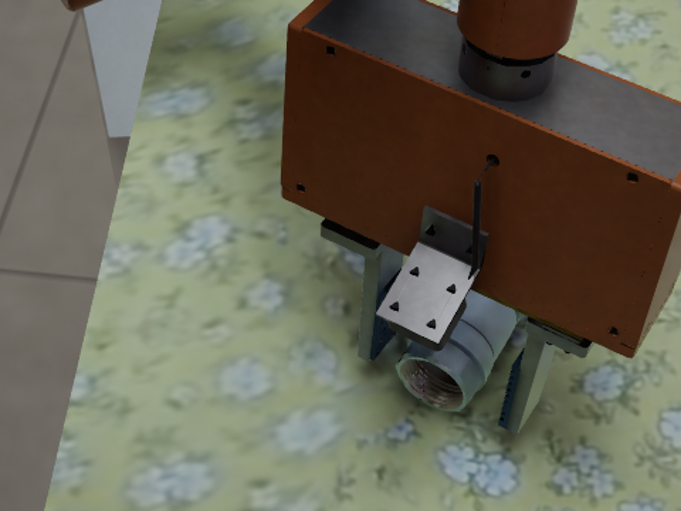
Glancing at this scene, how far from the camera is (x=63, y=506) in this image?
1.987ft

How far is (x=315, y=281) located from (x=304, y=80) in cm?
17.7

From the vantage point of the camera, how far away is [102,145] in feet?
5.72

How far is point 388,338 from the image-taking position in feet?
2.06

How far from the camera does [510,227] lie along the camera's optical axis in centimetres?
51.2

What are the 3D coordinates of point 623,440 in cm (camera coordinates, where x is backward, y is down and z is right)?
(-62.4, 8.4, 12.8)

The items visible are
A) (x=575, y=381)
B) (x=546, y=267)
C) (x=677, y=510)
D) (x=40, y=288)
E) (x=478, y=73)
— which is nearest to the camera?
(x=478, y=73)

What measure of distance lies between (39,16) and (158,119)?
1.21 m

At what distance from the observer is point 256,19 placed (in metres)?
0.80

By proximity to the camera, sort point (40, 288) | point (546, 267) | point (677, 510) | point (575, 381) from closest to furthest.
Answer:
point (546, 267) < point (677, 510) < point (575, 381) < point (40, 288)

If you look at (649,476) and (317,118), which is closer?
(317,118)

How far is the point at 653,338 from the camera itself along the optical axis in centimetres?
65.8

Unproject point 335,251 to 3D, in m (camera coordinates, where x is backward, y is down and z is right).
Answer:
(-0.692, -0.002, -0.002)

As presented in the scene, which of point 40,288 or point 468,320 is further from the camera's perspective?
point 40,288

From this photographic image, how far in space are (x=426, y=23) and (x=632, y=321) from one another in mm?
134

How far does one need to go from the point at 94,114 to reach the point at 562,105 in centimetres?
135.5

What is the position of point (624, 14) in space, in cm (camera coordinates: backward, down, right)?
(-79.9, -13.9, 16.4)

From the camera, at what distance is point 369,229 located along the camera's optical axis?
0.55m

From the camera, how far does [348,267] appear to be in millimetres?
686

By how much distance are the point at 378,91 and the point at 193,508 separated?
0.21m

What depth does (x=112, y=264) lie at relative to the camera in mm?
688

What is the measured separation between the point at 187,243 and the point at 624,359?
8.74 inches
